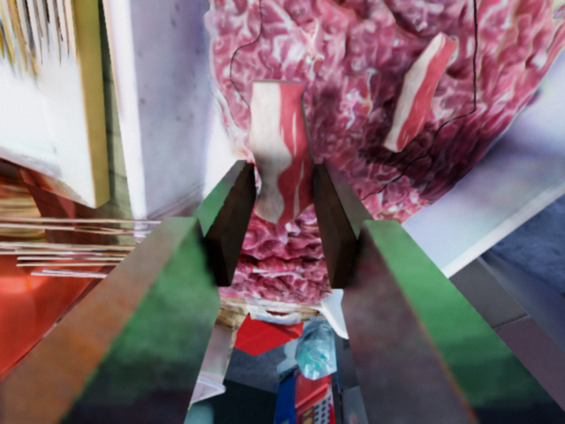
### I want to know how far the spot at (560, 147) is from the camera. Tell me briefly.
Roughly 11.6 centimeters.

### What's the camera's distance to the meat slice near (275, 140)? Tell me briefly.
Roughly 6.5 centimeters from the viewpoint.

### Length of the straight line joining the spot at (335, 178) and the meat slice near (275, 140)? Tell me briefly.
Approximately 2.3 centimeters.

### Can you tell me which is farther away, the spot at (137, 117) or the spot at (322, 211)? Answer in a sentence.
The spot at (137, 117) is farther.

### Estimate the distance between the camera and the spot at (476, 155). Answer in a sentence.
It's roughly 14.9 centimeters from the lens.

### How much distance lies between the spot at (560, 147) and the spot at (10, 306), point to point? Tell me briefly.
About 43.9 centimeters, straight-line.

